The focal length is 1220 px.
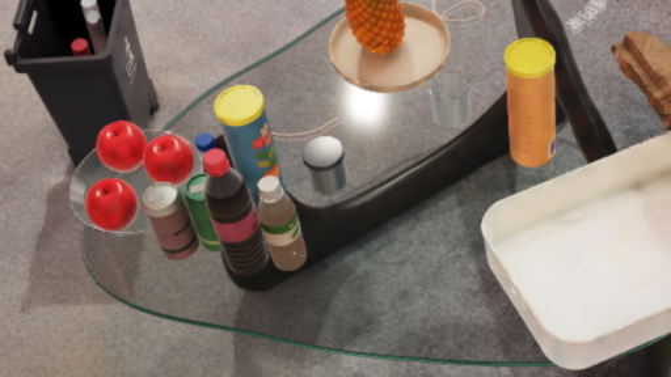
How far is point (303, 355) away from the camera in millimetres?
2081

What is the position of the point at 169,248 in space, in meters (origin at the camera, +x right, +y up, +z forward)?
(-0.235, -0.085, 1.726)

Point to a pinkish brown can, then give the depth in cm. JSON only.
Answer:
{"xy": [163, 211], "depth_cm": 166.8}

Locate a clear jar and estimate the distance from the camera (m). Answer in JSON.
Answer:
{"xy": [324, 151], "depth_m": 1.756}

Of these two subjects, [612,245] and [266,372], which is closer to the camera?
[612,245]

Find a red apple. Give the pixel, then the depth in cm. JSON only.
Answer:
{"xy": [172, 165], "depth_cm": 178.9}

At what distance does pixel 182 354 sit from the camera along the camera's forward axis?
212.0 cm

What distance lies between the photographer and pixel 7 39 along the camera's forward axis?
2727 mm

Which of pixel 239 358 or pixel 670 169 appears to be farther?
pixel 239 358

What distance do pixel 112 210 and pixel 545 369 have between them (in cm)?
75.8

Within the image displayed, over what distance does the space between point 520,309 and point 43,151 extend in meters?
1.254

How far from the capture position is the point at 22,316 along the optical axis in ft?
7.302

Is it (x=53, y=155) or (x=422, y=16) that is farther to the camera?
(x=53, y=155)

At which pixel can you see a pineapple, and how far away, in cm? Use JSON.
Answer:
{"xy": [376, 32], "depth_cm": 189.7}

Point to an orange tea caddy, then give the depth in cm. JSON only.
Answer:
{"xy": [527, 111], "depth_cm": 168.0}

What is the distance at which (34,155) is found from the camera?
2484mm

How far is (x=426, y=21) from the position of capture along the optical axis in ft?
6.542

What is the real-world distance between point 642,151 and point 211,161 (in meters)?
0.595

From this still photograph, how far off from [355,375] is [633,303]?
59.3 cm

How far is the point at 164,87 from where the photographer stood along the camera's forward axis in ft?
8.376

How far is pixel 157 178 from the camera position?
1.803 metres

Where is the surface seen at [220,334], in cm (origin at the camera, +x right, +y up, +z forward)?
(-20.1, -25.6, 213.4)
